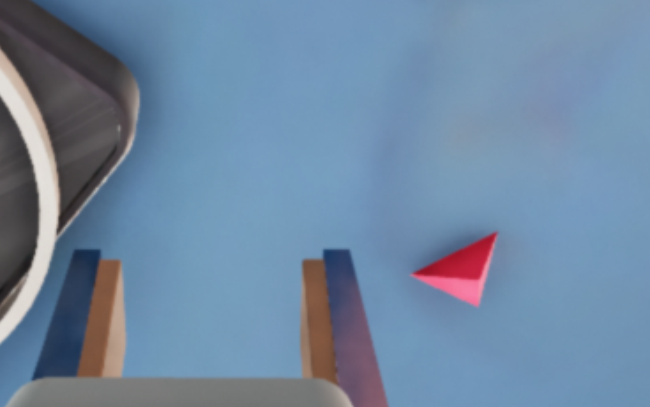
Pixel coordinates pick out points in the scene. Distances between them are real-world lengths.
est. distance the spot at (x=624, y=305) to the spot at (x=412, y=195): 0.048 metres
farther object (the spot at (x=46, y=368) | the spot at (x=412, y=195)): the spot at (x=412, y=195)
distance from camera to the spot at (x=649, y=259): 0.226 metres
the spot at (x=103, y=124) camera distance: 0.191 metres
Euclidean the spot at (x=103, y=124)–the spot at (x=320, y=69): 0.038 metres
